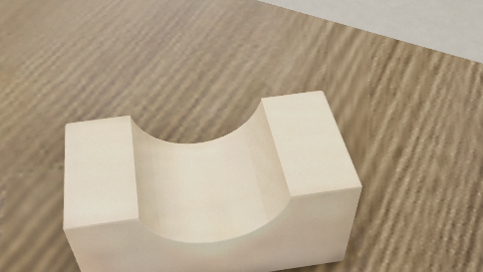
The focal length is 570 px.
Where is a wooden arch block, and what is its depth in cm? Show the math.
Position in the image: (151, 214)
Endpoints: (63, 213), (357, 173)
Size in the image = sqrt((357 - 63)^2 + (213 - 173)^2) = 297 px
Physical size ≈ 6.0 cm
Distance = focal length * physical size / size in the image = 570 * 6.0 / 297 = 11.5 cm
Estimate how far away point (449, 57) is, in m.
0.186
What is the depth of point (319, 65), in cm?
18.6
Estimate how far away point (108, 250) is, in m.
0.120
